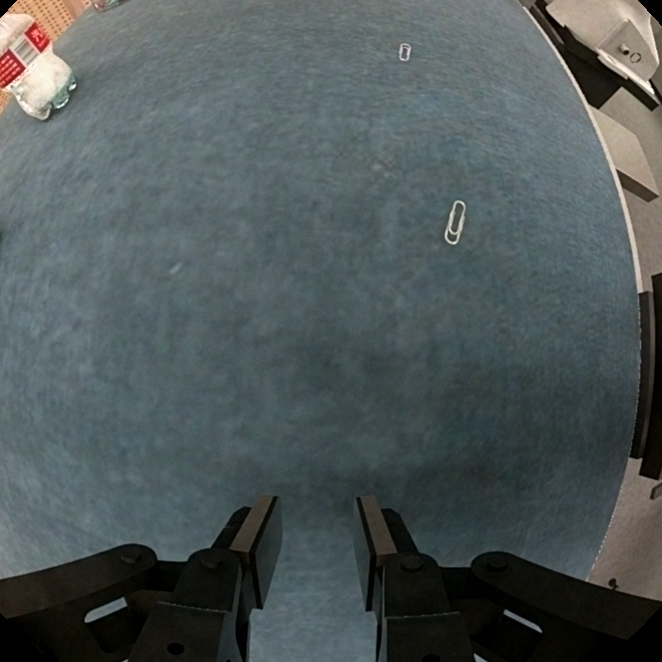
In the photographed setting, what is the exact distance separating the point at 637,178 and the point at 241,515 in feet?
1.509

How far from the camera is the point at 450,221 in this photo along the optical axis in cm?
14.7

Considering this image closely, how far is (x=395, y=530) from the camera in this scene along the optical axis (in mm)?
75

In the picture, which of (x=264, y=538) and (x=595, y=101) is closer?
(x=264, y=538)

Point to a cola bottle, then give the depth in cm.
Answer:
(62, 97), 14.0 cm

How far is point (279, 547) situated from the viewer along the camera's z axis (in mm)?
85

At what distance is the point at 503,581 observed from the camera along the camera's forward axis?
0.130 feet

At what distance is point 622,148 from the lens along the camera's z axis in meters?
0.193

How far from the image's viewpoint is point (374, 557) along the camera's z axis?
0.191 ft

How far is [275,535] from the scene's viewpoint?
0.266ft

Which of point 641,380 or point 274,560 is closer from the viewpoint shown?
point 274,560

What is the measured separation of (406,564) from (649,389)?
0.261m

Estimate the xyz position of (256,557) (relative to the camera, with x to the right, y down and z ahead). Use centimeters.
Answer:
(-1.8, 5.5, 5.8)

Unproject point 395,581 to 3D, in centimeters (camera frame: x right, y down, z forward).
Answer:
(1.3, 5.1, 4.7)

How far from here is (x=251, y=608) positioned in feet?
0.170

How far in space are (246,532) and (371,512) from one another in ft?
0.122

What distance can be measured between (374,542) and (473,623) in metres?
0.033
